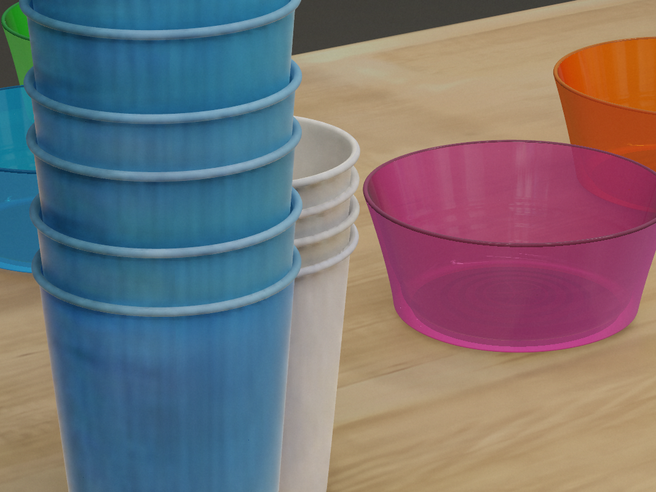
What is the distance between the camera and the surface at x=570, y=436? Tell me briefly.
Depth: 864mm.

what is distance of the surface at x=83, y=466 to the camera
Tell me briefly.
697mm, roughly.

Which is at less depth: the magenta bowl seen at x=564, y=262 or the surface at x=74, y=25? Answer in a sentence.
The surface at x=74, y=25 sits closer.

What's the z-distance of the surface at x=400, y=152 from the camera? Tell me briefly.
1150mm from the camera.

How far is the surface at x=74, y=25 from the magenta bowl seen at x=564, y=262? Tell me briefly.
Close to 311mm.

